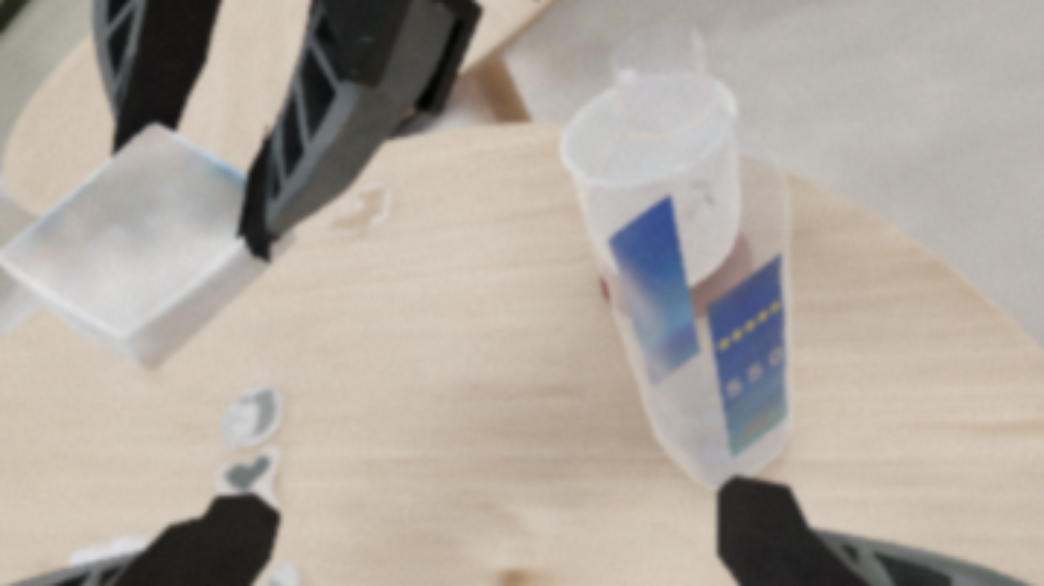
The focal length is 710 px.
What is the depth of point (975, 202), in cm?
138.2
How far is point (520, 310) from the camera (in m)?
0.478
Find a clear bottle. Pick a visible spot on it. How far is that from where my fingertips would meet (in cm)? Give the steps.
Where the fingertips would meet: at (477, 510), depth ≈ 12.3 cm
Clear bottle: at (701, 246), depth ≈ 22.5 cm
Forward = object depth - fingertip depth = 22.5 - 12.3 = 10.2 cm
Right of the fingertips ≈ 6.8 cm
Down from the fingertips ≈ -6.7 cm
Straight-line distance = √(forward² + right² + down²) = √(10.2² + 6.8² + (-6.7)²) = 14.0 cm
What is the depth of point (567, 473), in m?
0.391
